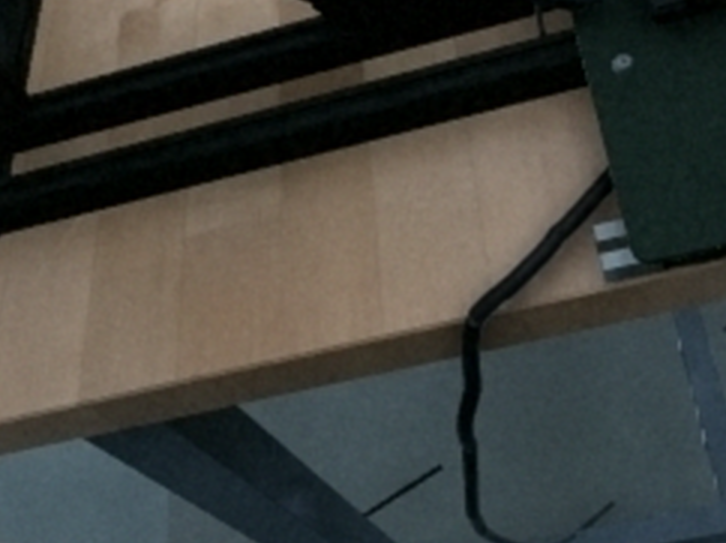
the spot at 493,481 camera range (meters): 1.097
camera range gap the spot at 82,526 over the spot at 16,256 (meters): 0.805
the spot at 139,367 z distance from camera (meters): 0.403
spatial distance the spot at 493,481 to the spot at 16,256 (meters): 0.766
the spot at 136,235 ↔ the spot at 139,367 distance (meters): 0.074
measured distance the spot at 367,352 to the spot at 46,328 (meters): 0.157
